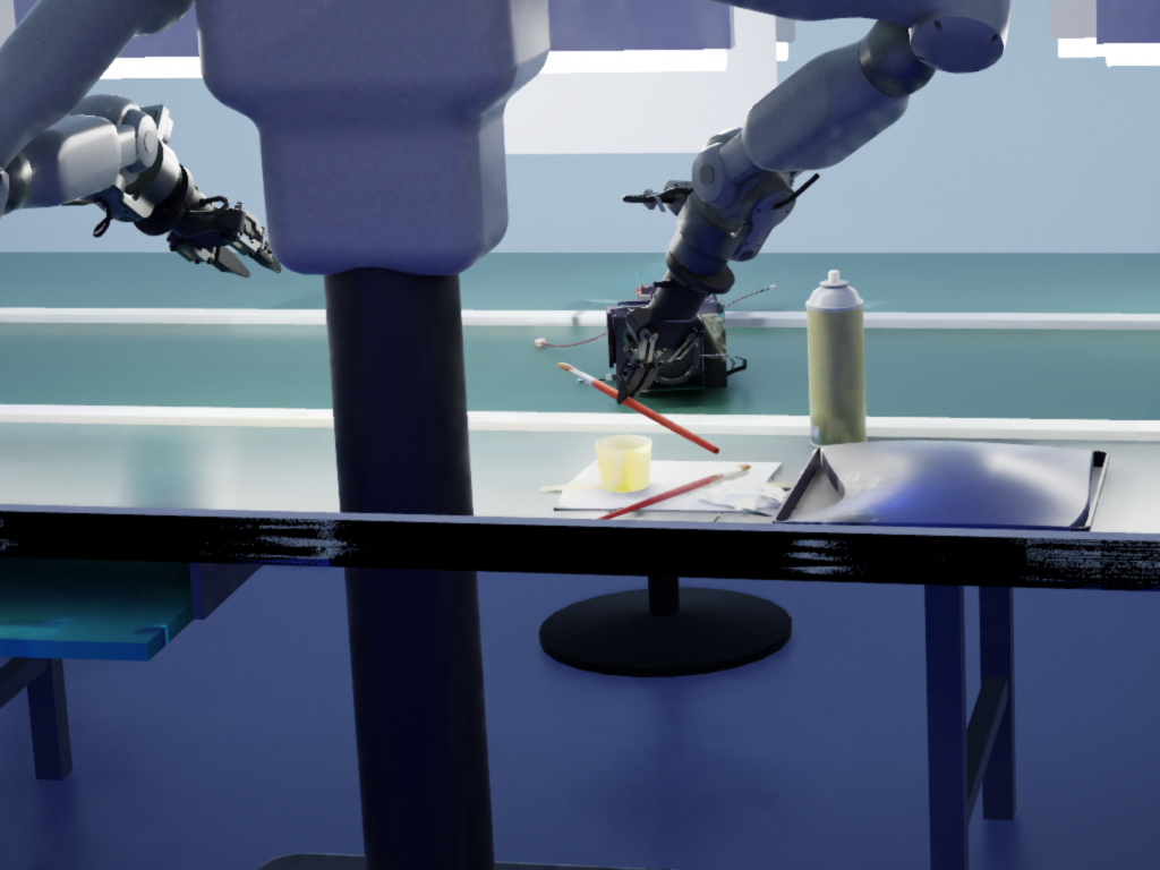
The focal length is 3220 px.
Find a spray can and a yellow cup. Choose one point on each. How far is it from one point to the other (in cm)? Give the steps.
Spray can: pixel (843, 337), depth ≈ 354.1 cm
Yellow cup: pixel (620, 469), depth ≈ 343.0 cm
Difference in the image plane ≈ 28.6 cm
Depth difference = 354.1 − 343.0 = 11.1 cm
Distance = √(difference in the image plane² + depth difference²) = √(28.6² + 11.1²) = 30.7 cm
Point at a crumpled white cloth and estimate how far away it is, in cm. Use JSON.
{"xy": [768, 501], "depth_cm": 335.8}
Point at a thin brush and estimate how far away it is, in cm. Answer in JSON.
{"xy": [673, 494], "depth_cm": 340.9}
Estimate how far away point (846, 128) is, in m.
3.10
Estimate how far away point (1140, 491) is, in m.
3.36
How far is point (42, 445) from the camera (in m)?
3.76
